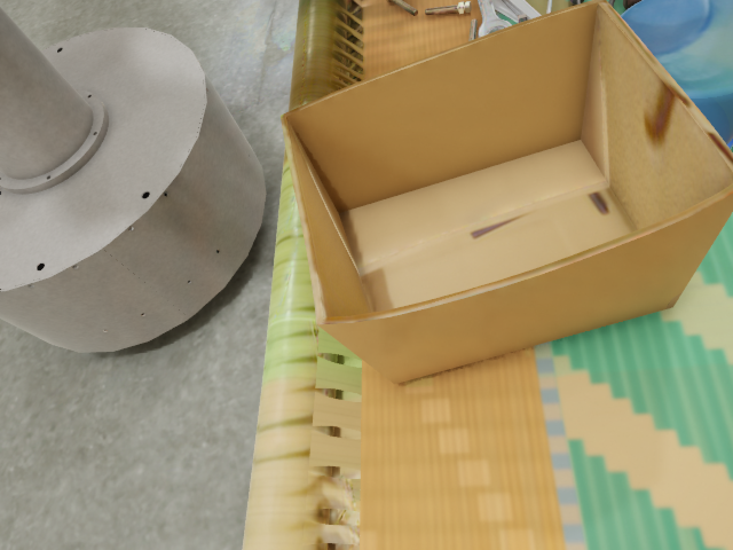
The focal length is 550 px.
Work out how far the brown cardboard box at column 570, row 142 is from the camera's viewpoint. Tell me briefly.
14.5 inches.
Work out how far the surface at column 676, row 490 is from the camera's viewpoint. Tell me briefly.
11.0 inches.
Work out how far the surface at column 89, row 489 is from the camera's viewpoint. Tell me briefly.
33.0 inches.
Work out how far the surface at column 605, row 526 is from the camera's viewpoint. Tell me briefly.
11.0 inches.
